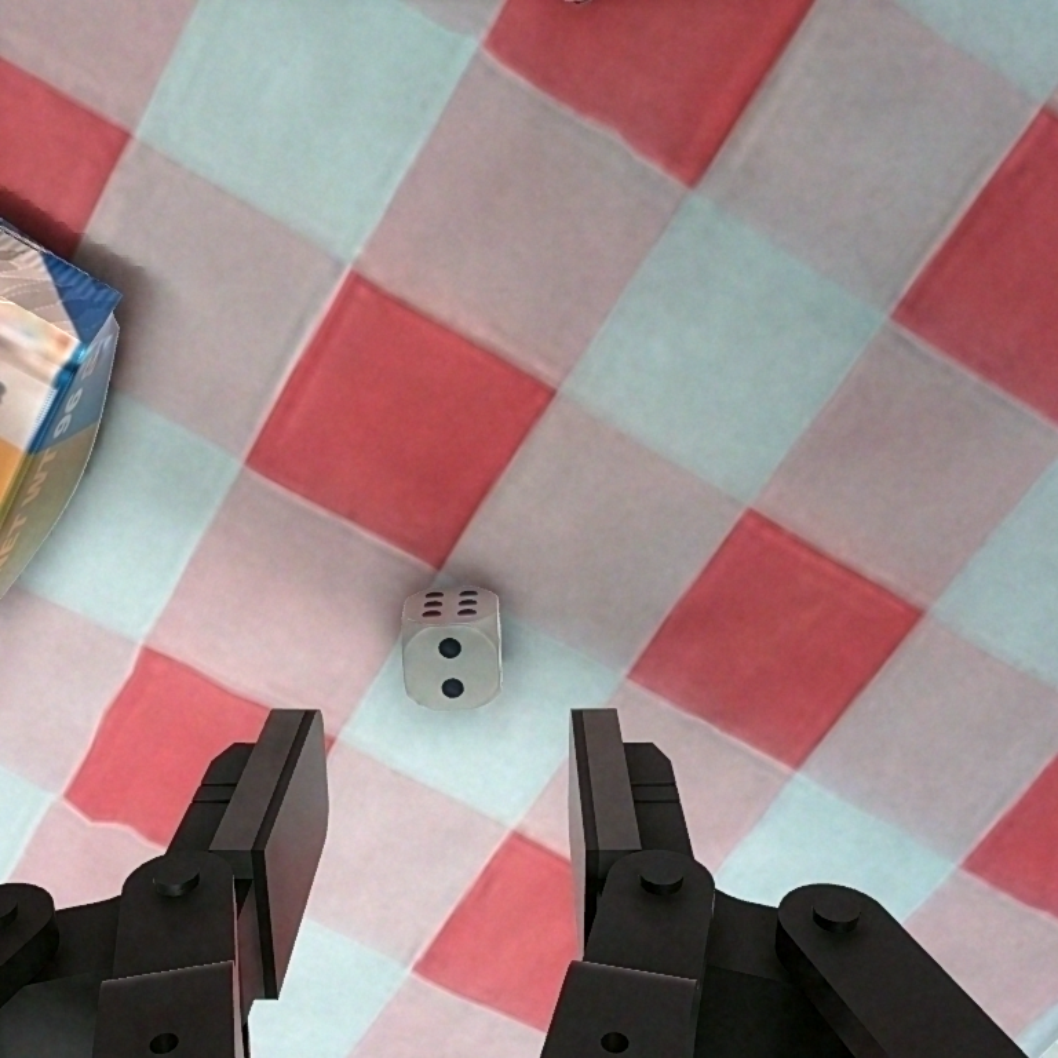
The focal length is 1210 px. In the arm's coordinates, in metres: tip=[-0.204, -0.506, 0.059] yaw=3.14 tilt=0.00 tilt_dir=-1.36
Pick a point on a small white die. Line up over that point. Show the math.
Small white die: at (431, 660)
Spot straight below the gripper: (459, 665)
Offset right in the picture ≈ -0.004 m
Offset up in the picture ≈ 0.001 m
Picture right, in the arm's axes = (cos(yaw), sin(yaw)) = (cos(3.14), sin(3.14)) = (-1.000, 0.002)
Picture up, in the arm's axes = (-sin(yaw), cos(yaw)) = (-0.002, -1.000)
Move = offset right * picture right + offset up * picture up = -0.004 * (-1.000, 0.002) + 0.001 * (-0.002, -1.000) = (0.004, -0.001) m
Goal = tip + move = (-0.204, -0.506) + (0.004, -0.001) = (-0.200, -0.507) m
Distance to move = sqrt(0.004^2 + (-0.001)^2) = 0.004 m
Lined up to begin with (within 0.02 m)? 0.004 < 0.02, so yes
